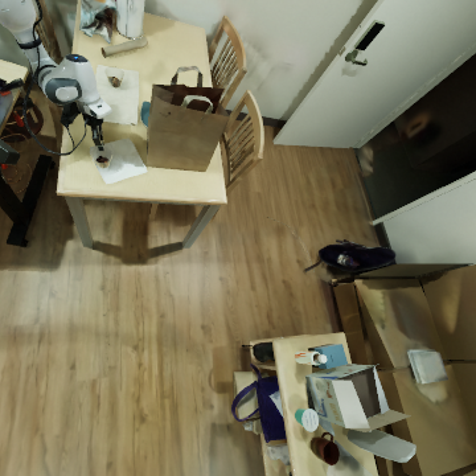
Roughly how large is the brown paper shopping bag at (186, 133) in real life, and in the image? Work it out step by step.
Actual size ≈ 44.6 cm
Opposite edges: (183, 170), (194, 66)
Size in pixels = √((194 − 183)² + (170 − 66)²) = 105 px
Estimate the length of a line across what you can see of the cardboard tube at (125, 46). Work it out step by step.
Actual size ≈ 27.0 cm
Opposite edges: (102, 53), (147, 41)
Size in pixels = √((147 − 102)² + (53 − 41)²) = 47 px
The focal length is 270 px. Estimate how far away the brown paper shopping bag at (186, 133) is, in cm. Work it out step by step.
Depth = focal length × actual size / size in pixels = 270 × 44.6 / 105 = 114.7 cm
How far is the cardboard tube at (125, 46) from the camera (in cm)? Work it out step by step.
Depth = focal length × actual size / size in pixels = 270 × 27.0 / 47 = 155.1 cm
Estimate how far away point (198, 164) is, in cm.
132.3
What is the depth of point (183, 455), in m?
1.58
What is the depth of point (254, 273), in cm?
214.1
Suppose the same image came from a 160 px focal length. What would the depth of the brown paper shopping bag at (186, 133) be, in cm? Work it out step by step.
Depth = focal length × actual size / size in pixels = 160 × 44.6 / 105 = 68.0 cm
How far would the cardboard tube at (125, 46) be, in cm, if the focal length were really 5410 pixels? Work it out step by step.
Depth = focal length × actual size / size in pixels = 5410 × 27.0 / 47 = 3107.9 cm
